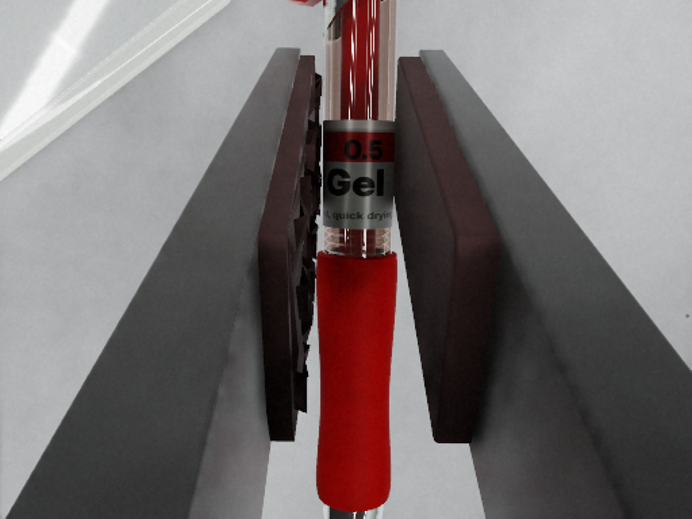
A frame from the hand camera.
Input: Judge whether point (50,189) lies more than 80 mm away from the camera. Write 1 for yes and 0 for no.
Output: 1
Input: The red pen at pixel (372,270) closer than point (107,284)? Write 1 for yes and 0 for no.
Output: 1
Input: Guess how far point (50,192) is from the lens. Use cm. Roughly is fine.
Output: 16 cm.
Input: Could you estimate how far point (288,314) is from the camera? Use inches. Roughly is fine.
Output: 2 in.
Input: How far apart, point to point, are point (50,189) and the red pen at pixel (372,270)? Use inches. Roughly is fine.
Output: 4 in.
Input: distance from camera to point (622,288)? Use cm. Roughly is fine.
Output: 4 cm.
